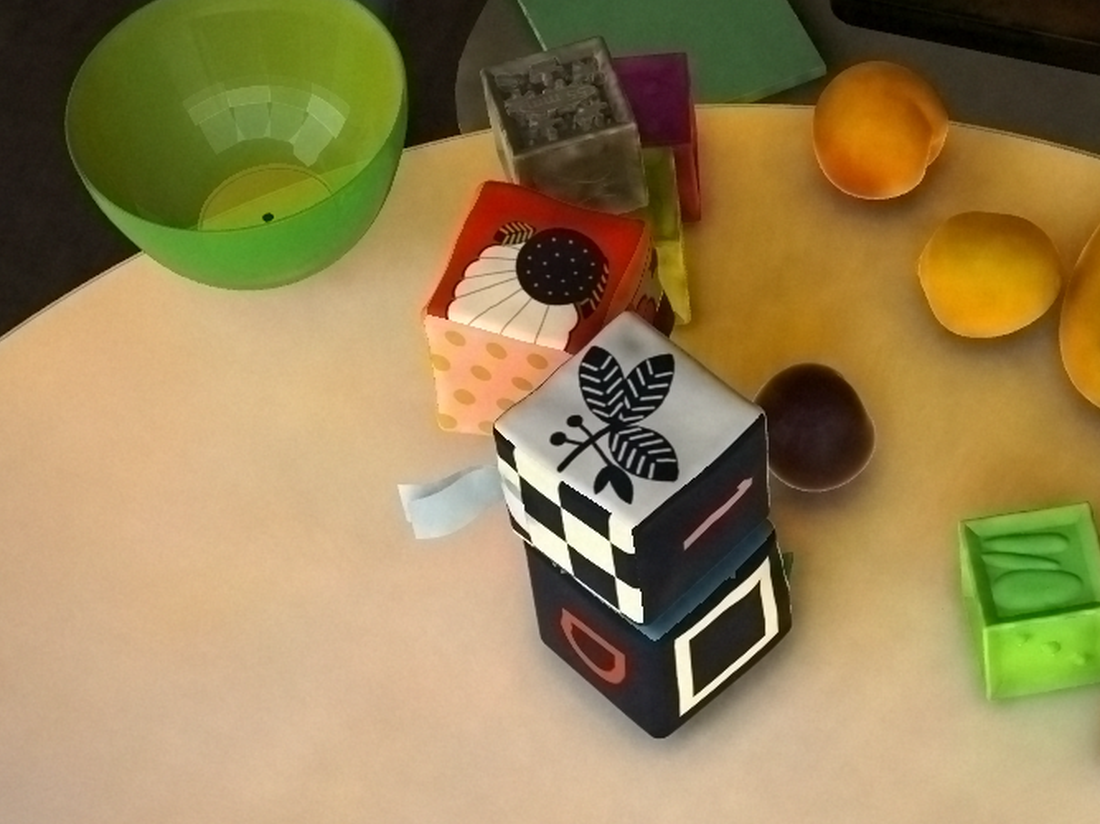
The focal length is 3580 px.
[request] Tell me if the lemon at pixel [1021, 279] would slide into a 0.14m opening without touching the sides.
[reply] Yep.
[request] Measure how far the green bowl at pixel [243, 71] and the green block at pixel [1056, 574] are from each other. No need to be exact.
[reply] It's about 0.5m.
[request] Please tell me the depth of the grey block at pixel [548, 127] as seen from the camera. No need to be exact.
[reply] Estimated at 1.5m.
